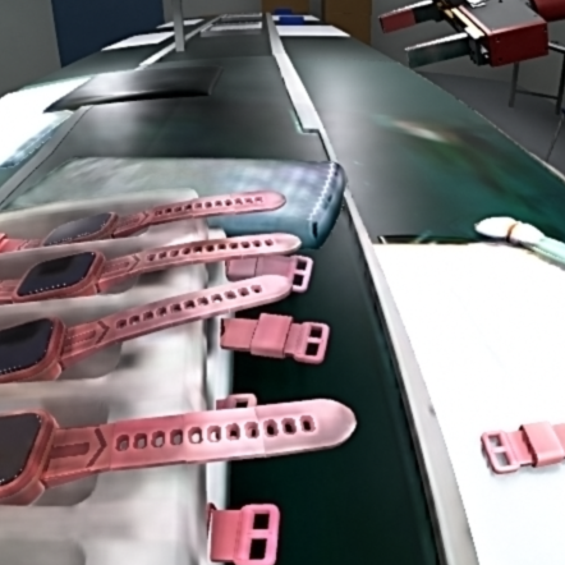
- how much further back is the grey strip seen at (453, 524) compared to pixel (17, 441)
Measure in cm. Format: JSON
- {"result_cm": 2.5}
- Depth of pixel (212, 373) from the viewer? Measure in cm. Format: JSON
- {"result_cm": 23.0}
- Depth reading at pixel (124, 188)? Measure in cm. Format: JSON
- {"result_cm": 46.0}
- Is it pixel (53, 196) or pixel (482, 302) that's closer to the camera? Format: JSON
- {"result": "pixel (482, 302)"}
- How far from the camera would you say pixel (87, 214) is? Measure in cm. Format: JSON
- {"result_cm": 33.3}
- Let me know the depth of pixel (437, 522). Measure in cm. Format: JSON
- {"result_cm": 18.5}
